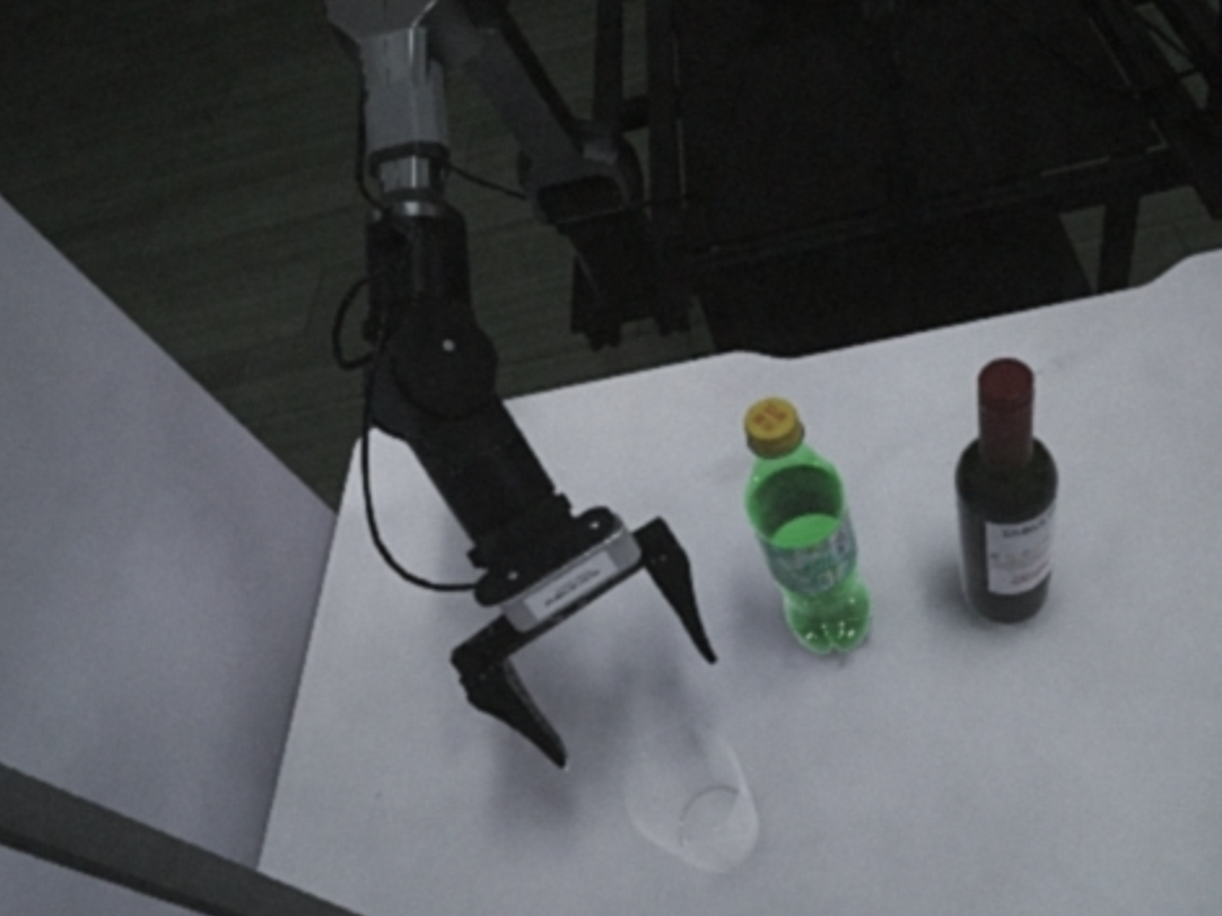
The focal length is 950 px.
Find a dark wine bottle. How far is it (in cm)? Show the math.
Position in the image: (1000, 520)
Edge pixels: (958, 511), (1055, 511)
Size in the image = 1055 - 958 = 97 px
Actual size ≈ 5.7 cm
Depth = focal length * actual size / size in the image = 950 * 5.7 / 97 = 55.8 cm
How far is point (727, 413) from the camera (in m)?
0.849
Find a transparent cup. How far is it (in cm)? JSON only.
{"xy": [701, 779], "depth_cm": 63.6}
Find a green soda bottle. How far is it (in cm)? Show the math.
Position in the image: (784, 525)
Edge pixels: (763, 556), (852, 530)
Size in the image = sqrt((852 - 763)^2 + (556 - 530)^2) = 93 px
Actual size ≈ 5.8 cm
Depth = focal length * actual size / size in the image = 950 * 5.8 / 93 = 59.2 cm
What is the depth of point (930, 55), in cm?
113.2
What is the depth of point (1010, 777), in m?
0.609
